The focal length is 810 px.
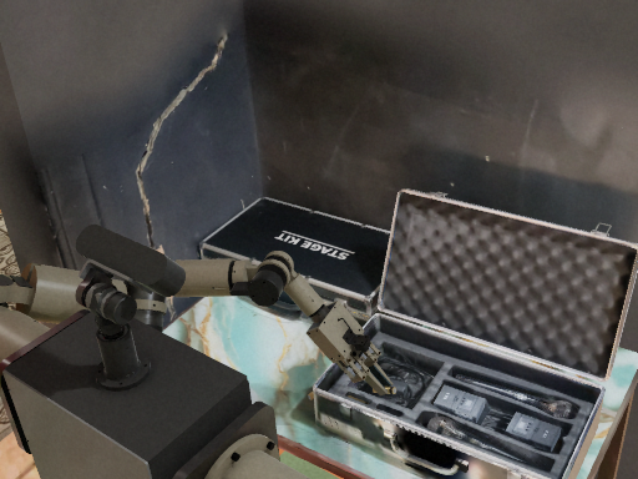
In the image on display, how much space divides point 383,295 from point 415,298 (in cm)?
7.7

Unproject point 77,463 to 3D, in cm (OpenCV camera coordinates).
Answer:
(-31.8, 29.5, 106.7)

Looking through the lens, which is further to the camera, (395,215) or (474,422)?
(395,215)

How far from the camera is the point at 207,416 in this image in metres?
0.997

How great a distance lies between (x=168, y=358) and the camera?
42.57 inches

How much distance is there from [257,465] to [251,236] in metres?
1.095

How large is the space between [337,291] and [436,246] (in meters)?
0.258

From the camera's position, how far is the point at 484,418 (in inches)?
64.42

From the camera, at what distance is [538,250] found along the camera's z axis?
1.607 meters

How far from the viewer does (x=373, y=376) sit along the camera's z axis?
1.556 m

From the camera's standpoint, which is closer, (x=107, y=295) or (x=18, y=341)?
(x=107, y=295)

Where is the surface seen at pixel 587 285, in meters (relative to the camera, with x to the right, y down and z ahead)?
(0.520, 0.088, 1.567)

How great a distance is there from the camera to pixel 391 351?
5.829ft

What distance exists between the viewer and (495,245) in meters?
1.651

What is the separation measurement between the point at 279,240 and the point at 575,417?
0.818m

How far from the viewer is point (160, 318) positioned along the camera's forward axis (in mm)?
1500

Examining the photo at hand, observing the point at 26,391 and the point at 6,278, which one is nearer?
the point at 26,391
